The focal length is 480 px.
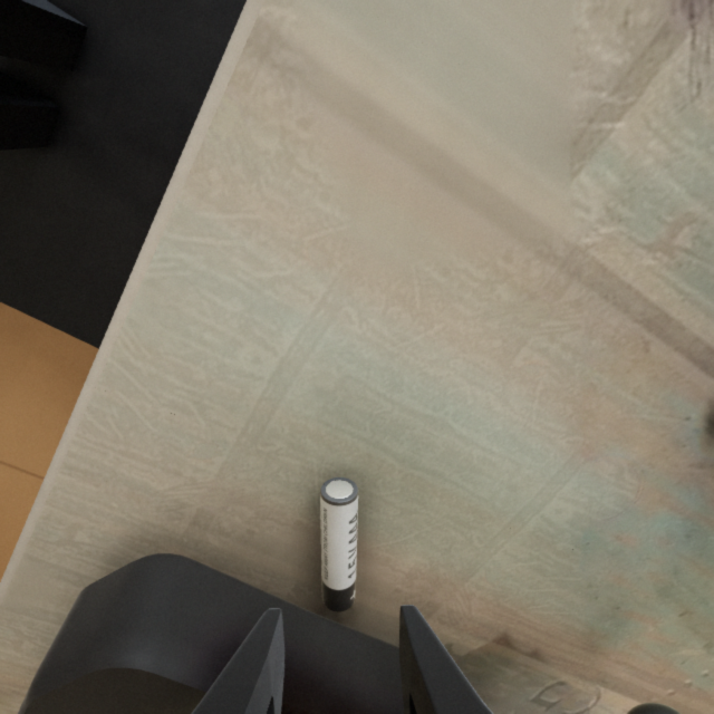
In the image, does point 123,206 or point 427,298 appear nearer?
point 427,298

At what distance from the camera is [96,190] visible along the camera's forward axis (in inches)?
23.80

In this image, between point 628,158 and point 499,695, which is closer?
point 628,158

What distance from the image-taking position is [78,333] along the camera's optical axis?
0.687m

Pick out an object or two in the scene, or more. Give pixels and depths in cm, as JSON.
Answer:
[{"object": "white battery", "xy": [343, 538], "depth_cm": 13.0}]

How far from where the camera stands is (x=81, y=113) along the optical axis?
0.567 meters

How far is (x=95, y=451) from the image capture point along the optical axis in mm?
127

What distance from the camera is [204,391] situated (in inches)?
4.74

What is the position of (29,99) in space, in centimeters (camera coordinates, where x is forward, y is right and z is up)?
(52.1, -35.7, 28.0)

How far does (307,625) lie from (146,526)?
0.177ft

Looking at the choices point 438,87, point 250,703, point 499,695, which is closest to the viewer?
point 250,703

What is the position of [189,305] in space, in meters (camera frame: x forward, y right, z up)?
(0.110, -0.039, 0.012)

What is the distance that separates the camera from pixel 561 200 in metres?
0.104

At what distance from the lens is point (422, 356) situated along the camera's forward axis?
0.119 m

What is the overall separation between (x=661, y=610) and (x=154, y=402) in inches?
7.07

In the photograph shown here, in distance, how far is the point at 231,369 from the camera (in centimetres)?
11.8

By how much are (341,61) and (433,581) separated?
14.6cm
